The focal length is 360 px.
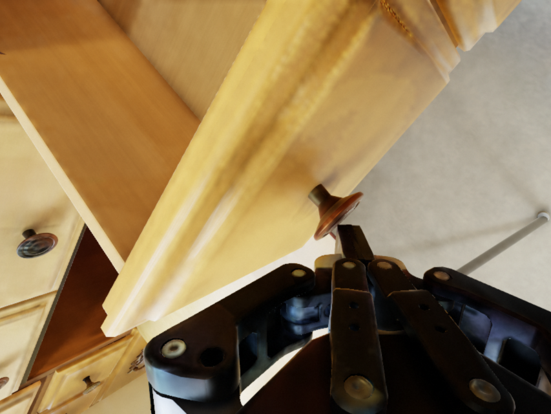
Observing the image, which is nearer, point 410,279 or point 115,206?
point 410,279

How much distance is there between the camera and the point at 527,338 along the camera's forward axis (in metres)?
0.096

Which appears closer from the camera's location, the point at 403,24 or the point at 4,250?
the point at 403,24

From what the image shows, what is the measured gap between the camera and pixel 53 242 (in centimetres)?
32.2

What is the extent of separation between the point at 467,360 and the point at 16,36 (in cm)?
30.5

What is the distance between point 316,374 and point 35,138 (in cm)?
19.4

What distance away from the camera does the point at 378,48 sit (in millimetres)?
105

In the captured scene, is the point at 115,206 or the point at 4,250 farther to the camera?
the point at 4,250

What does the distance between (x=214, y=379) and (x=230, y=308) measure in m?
0.025

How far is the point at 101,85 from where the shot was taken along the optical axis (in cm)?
25.6

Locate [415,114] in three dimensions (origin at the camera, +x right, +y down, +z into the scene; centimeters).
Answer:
(7.8, -5.2, 19.5)

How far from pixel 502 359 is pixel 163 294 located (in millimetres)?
126

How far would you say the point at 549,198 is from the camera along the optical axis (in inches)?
24.81

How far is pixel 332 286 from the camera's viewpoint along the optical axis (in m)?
0.112

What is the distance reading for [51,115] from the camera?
209 millimetres

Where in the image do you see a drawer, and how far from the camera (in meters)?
(70, 392), 0.713 meters

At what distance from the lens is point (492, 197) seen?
2.240 feet

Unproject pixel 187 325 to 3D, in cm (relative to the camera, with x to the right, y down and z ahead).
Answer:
(-2.3, 3.1, 9.6)
